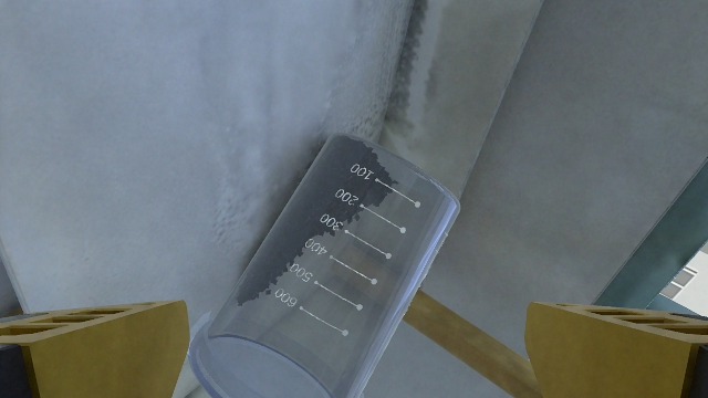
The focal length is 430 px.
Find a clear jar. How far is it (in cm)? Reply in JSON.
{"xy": [313, 346], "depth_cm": 19.8}
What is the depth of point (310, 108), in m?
0.22
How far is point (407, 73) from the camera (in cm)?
27.4
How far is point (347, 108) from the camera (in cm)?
25.1
